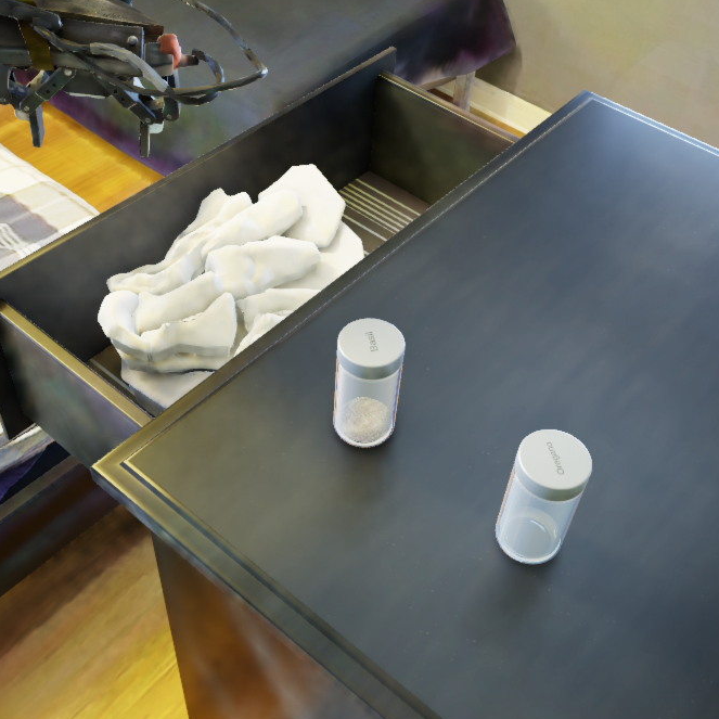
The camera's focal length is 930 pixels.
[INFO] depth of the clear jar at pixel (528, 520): 57 cm.
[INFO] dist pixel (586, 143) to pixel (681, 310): 24 cm.
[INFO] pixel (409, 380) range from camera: 71 cm.
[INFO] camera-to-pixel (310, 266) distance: 94 cm.
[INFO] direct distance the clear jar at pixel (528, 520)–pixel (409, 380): 18 cm.
